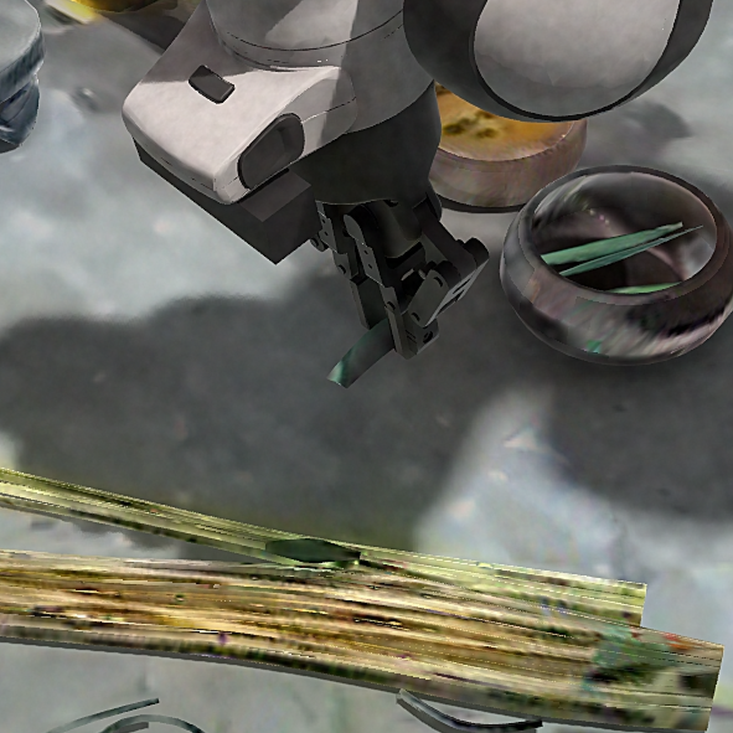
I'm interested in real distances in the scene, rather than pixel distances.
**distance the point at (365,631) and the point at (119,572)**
0.123 m

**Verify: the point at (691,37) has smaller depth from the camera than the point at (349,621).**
yes

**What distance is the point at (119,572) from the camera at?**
0.887 m

